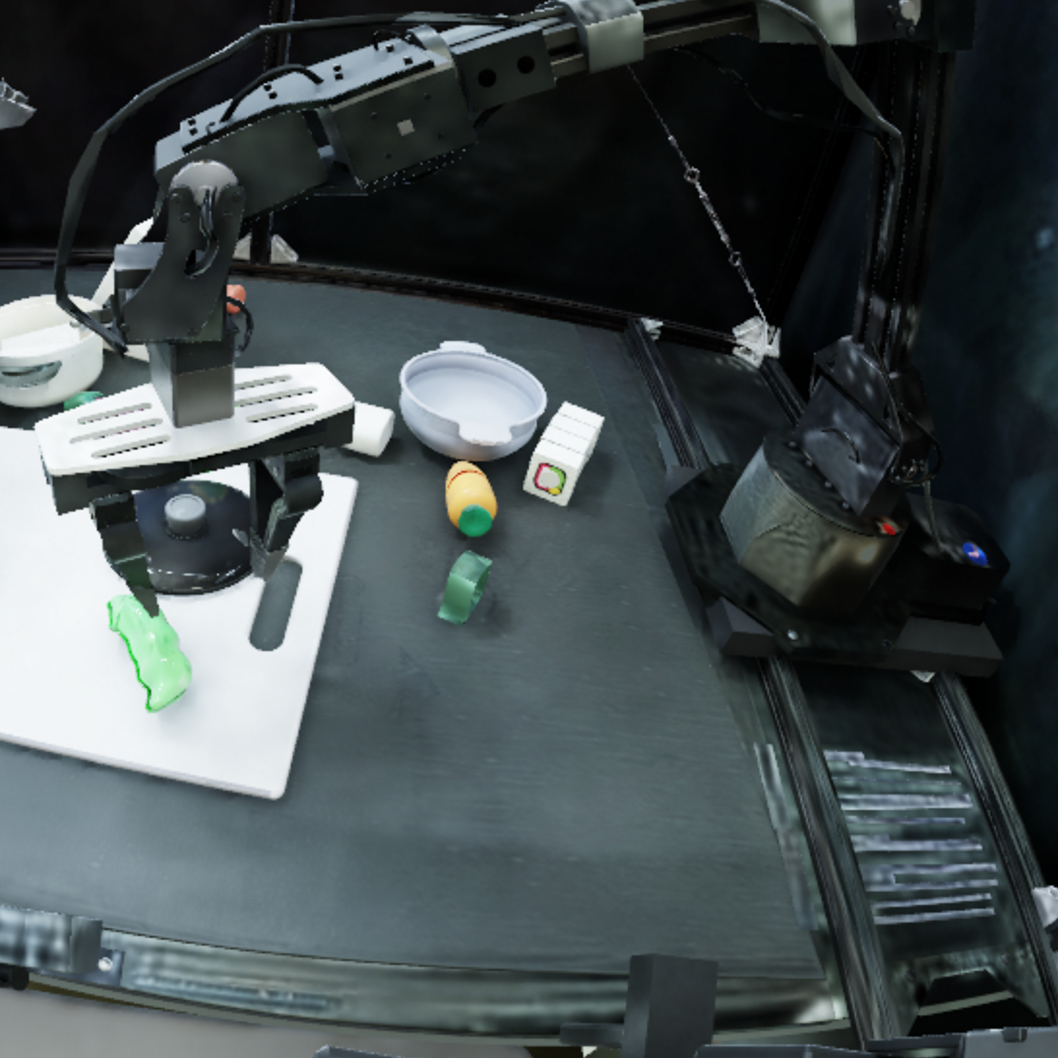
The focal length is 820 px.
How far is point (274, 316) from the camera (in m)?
0.790
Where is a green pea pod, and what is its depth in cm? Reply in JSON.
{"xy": [161, 671], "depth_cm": 41.9}
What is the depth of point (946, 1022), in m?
0.517
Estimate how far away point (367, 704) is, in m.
0.475
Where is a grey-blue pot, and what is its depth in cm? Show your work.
Position in the image: (498, 402)
Opposite edges: (403, 369), (530, 436)
Size in pixels = √((530 − 403)² + (436 − 369)²) = 144 px
Physical size ≈ 12.0 cm
Depth = focal length × physical size ÷ size in pixels = 820 × 12.0 ÷ 144 = 68.3 cm
